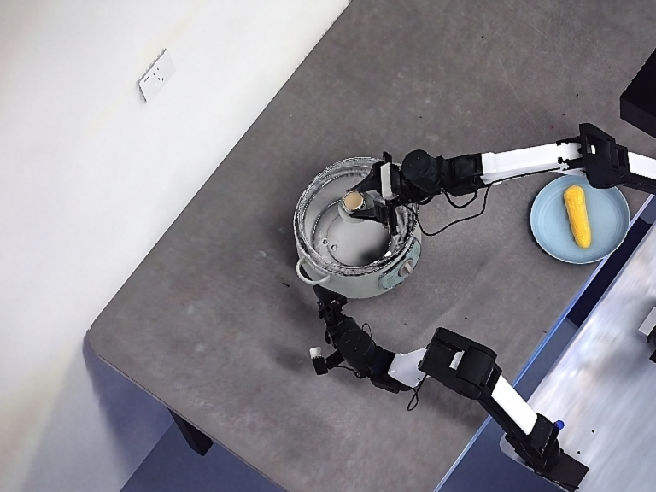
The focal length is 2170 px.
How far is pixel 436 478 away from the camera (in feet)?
13.712

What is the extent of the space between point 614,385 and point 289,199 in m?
0.770

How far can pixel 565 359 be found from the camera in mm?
4240

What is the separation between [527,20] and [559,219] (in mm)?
461

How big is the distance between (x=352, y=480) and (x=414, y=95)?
835mm

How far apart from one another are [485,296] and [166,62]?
31.76 inches

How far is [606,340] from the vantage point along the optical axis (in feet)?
13.961

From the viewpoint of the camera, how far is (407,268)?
4250 millimetres

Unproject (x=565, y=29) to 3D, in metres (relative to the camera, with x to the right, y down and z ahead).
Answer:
(0.493, -0.451, 4.523)

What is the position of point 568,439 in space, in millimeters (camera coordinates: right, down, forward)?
(462, 371, 4172)

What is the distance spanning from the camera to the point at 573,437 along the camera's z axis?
13.688 ft

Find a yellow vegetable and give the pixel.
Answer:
(571, 198)

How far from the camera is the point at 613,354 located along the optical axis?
4.228 m

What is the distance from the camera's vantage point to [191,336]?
14.287 ft

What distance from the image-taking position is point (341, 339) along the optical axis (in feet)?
13.324

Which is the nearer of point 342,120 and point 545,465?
point 545,465

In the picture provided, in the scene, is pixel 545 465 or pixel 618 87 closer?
pixel 545 465
